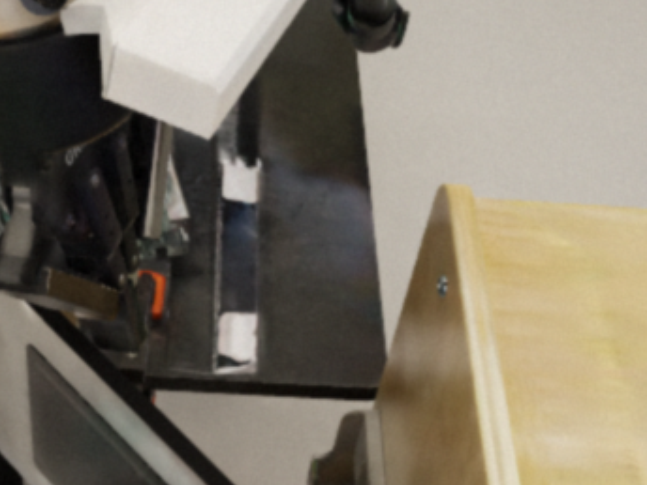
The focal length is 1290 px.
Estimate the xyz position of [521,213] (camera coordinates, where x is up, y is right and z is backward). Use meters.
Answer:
(0.013, 0.091, -0.599)

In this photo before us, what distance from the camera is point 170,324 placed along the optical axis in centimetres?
90.0

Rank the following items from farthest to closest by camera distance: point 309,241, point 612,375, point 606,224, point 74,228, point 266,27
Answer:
point 309,241, point 606,224, point 612,375, point 74,228, point 266,27

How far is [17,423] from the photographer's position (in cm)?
66.0

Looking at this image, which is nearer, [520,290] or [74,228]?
[74,228]

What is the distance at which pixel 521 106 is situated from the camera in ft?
7.172

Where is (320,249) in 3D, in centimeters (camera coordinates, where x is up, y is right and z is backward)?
(-0.5, -0.2, -96.8)

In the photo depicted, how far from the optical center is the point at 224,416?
169.3 cm

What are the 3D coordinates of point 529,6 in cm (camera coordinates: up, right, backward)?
(43.0, 37.4, -237.2)

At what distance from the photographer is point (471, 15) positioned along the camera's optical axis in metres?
2.331

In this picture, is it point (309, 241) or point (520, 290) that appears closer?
point (520, 290)

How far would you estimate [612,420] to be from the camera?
1.731ft

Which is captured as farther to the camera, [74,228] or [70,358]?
[70,358]

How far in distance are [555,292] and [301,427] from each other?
1.159 meters

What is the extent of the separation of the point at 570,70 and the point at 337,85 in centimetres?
125.2

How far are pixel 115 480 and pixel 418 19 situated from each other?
180.6 cm

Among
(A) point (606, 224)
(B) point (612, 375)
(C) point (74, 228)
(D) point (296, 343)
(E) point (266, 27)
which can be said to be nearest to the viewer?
(E) point (266, 27)

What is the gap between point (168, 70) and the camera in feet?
1.298

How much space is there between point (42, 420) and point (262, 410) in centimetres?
109.3

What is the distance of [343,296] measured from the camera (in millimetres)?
940

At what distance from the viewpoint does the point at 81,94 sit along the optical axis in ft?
1.503

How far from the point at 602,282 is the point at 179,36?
0.835 feet

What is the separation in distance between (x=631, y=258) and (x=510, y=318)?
7.2 cm
